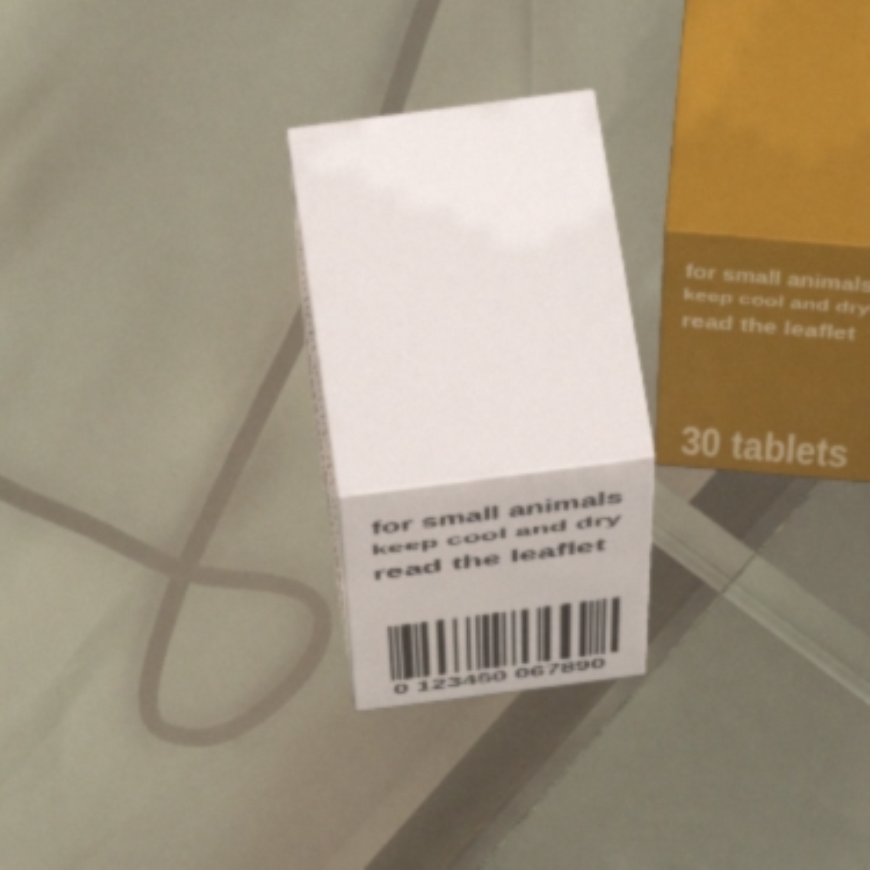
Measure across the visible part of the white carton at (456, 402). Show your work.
Real size ~ 6.2 cm
Opposite edges: (316, 421), (642, 379)
Size in pixels = sqrt((642 - 316)**2 + (421 - 379)**2) = 329 px
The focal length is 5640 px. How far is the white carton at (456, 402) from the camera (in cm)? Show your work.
Depth = focal length * real size / size in pixels = 5640 * 6.2 / 329 = 106.3 cm
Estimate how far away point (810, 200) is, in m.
1.075
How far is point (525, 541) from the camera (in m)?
1.084
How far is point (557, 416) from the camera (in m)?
1.059
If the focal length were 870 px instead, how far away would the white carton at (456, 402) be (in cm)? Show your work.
Depth = focal length * real size / size in pixels = 870 * 6.2 / 329 = 16.4 cm
